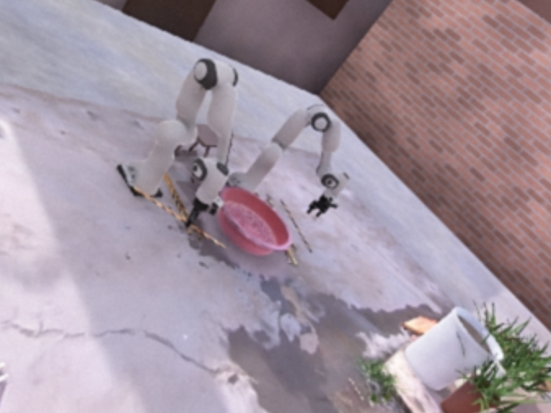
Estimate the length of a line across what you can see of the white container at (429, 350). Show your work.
Physical size ≈ 47.8 cm
Edges: (421, 380), (485, 327)
Size in the image = √((485 − 421)² + (380 − 327)²) = 83 px
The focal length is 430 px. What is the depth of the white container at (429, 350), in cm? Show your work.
Depth = focal length × physical size / size in the image = 430 × 47.8 / 83 = 247.6 cm
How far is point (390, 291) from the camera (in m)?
3.149
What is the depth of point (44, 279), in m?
1.475
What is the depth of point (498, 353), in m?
2.339
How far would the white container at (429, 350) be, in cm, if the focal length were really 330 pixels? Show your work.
Depth = focal length × physical size / size in the image = 330 × 47.8 / 83 = 190.0 cm
